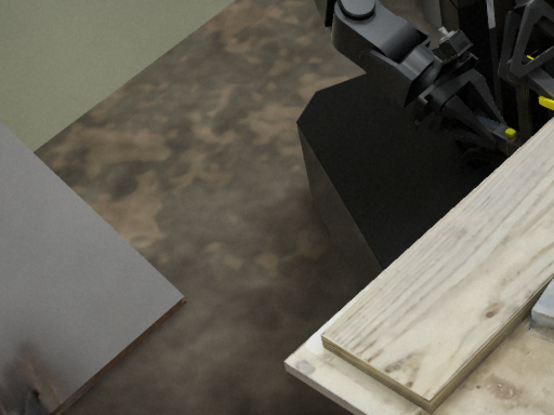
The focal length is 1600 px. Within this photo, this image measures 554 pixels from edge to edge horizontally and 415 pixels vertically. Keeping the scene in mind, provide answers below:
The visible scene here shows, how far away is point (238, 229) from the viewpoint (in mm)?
3111

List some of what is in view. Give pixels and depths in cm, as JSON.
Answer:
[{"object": "long wooden board", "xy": [465, 277], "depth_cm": 163.5}]

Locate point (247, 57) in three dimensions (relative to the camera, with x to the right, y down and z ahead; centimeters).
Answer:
(-6.5, -32.8, 349.2)

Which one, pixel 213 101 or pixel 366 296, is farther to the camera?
pixel 213 101

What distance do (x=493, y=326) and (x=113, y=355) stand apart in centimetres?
141.5

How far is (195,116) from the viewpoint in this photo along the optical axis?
337.9cm

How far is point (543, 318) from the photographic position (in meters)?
1.588

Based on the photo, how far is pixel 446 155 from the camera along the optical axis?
2807mm

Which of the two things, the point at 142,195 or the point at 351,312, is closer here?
the point at 351,312

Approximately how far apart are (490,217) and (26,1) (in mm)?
1728

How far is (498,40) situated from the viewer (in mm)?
2697

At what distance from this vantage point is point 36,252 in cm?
280.3

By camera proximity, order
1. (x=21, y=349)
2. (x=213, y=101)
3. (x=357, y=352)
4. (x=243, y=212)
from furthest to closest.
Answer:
1. (x=213, y=101)
2. (x=243, y=212)
3. (x=21, y=349)
4. (x=357, y=352)

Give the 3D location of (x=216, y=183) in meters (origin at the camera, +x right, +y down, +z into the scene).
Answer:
(-0.121, -0.049, 3.218)

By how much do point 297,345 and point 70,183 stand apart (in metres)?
0.690

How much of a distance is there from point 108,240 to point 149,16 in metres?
0.756

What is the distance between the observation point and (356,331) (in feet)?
5.273

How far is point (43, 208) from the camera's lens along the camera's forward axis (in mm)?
2810
